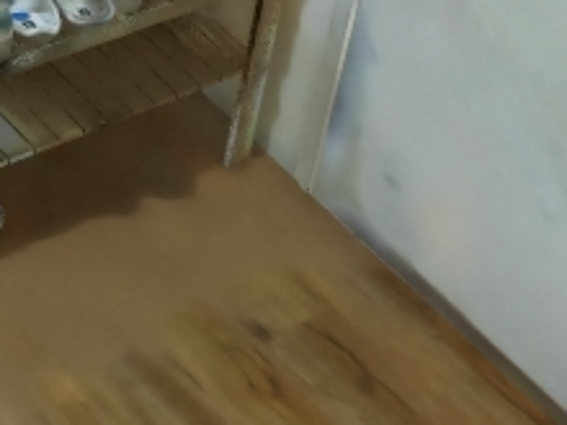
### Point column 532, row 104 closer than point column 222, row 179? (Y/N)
Y

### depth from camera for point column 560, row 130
255 cm

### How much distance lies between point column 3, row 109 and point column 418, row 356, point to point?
78 cm

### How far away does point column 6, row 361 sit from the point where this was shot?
272 cm

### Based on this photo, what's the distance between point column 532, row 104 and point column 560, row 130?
6 cm

